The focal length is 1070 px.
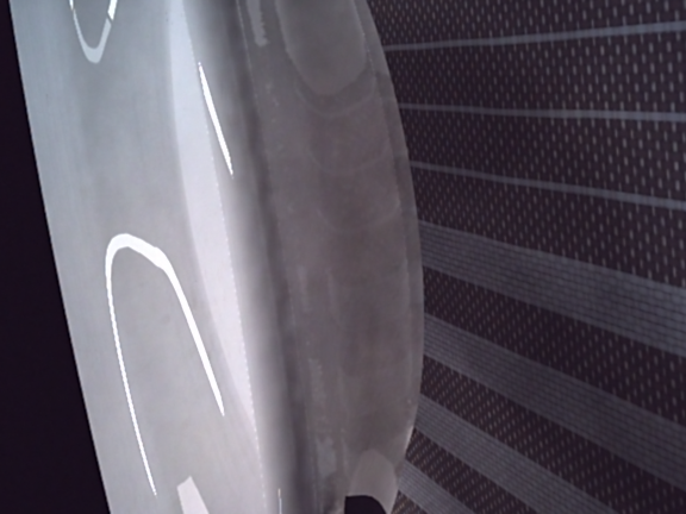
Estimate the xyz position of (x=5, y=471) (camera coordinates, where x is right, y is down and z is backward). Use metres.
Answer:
(-0.494, 0.314, -1.572)

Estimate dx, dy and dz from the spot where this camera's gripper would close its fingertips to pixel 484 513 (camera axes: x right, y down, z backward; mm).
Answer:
(35, 27, -128)

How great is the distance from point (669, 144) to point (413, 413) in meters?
0.053

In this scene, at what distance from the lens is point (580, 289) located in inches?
7.16

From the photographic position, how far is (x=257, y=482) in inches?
8.41

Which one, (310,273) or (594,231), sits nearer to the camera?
(310,273)

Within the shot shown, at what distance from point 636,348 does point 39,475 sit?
5.045ft

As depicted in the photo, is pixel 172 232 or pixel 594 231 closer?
pixel 594 231

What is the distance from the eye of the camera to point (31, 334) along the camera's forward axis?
5.076 feet

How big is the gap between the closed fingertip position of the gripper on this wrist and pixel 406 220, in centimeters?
4.8

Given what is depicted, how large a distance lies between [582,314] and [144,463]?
109 mm

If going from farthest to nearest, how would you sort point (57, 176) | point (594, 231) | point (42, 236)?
point (42, 236), point (57, 176), point (594, 231)

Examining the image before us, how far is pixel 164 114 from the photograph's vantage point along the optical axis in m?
0.238

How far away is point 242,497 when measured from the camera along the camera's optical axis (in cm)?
21.7

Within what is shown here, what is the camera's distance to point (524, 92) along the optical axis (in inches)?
7.33

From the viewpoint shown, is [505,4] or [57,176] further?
[57,176]

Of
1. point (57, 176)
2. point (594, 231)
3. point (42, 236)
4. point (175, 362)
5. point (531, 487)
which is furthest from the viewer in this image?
point (42, 236)

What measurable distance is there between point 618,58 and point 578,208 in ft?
0.093

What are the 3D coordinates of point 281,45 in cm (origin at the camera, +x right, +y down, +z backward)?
(-0.6, -2.1, -10.5)

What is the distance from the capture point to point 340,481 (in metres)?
0.111

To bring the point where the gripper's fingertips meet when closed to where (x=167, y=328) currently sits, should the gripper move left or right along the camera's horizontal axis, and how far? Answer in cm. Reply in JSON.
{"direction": "left", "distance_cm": 3.7}

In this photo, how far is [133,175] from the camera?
0.818 feet

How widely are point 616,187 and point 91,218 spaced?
0.445 ft

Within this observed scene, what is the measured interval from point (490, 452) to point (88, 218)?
109 millimetres

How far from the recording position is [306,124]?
109 millimetres

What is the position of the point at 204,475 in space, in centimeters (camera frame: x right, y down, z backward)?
(-3.0, 4.7, -22.8)

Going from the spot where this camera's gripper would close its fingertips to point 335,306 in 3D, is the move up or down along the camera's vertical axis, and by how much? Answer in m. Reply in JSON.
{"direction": "up", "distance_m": 0.025}
